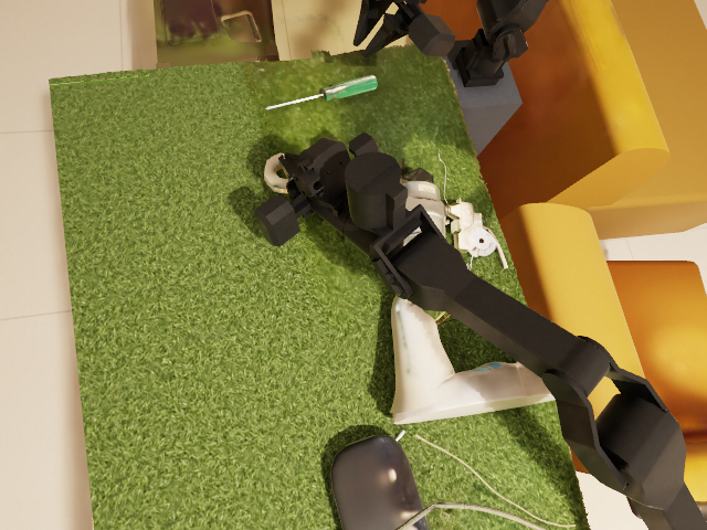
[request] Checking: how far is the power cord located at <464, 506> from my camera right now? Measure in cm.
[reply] about 49.3 cm
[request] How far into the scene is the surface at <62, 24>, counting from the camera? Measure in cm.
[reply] about 144.0 cm
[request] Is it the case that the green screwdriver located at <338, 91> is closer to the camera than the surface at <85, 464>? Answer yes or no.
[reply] yes
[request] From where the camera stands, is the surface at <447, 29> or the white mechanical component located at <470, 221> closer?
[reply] the surface at <447, 29>
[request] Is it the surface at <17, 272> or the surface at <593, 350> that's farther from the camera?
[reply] the surface at <17, 272>
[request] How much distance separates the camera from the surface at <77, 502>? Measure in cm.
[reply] about 107.6 cm
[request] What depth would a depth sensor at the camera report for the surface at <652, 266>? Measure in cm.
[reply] about 113.5 cm
